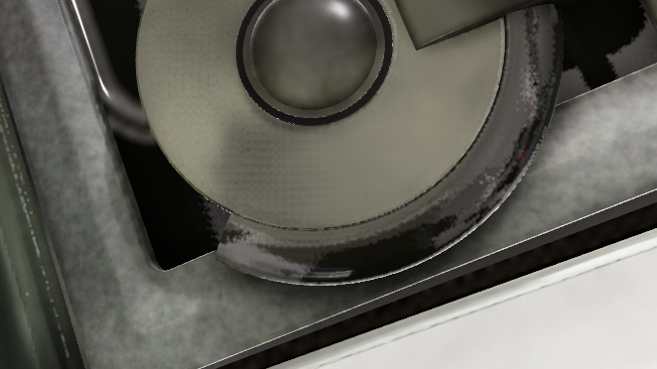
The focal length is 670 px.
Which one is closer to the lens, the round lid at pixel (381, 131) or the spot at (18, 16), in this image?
the round lid at pixel (381, 131)
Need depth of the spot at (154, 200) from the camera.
approx. 201 millimeters
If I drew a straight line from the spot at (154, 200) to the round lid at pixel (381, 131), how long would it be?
approx. 84 millimeters
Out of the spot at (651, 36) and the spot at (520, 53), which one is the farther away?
the spot at (651, 36)
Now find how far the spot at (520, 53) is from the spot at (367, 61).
approx. 32 millimeters
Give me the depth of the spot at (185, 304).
approx. 161 millimeters
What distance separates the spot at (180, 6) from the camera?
approx. 157 millimeters
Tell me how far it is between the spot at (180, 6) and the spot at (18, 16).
approx. 53 millimeters
